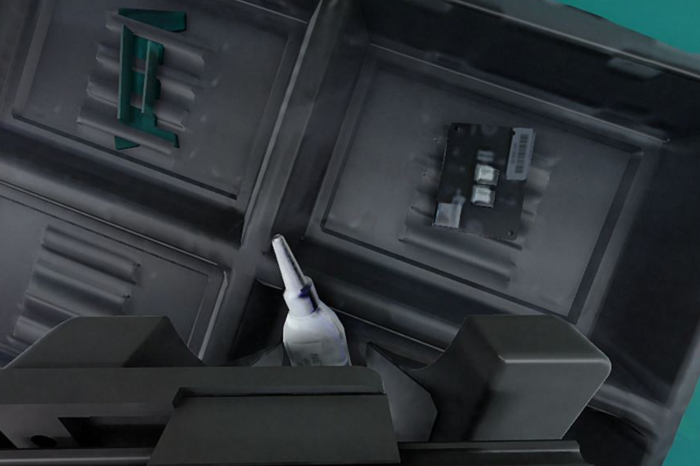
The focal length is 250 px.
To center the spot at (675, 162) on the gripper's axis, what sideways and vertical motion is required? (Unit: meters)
To center the spot at (675, 162) on the tool axis, the gripper moves 0.206m to the right and 0.101m up.
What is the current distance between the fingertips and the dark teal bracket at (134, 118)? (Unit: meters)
Close to 0.199m.
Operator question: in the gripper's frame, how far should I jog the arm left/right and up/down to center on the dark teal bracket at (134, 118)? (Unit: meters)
It's 0.130m to the left and 0.123m up in the gripper's frame.
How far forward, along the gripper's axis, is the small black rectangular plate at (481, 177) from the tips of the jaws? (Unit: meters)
0.041m ahead.
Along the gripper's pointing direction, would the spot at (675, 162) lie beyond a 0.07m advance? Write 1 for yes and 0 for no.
0
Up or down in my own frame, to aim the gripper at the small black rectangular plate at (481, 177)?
It's up in the gripper's frame.
